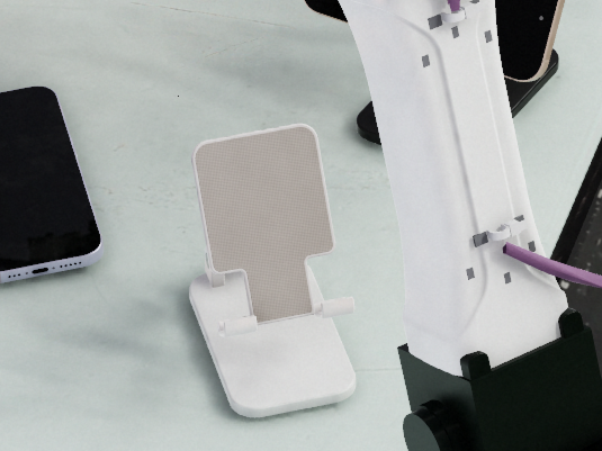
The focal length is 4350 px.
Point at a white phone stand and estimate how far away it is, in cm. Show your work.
Pixel: (268, 223)
Edges: (238, 134), (293, 410)
Apparent size = √((293 - 238)² + (410 - 134)²) = 281 px
Real size ≈ 13.9 cm
Depth = focal length × real size / apparent size = 4350 × 13.9 / 281 = 215.2 cm
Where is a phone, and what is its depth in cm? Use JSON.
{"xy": [34, 170], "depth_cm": 228.9}
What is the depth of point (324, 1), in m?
2.315
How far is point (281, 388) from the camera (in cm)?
215.5
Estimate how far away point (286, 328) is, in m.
2.190
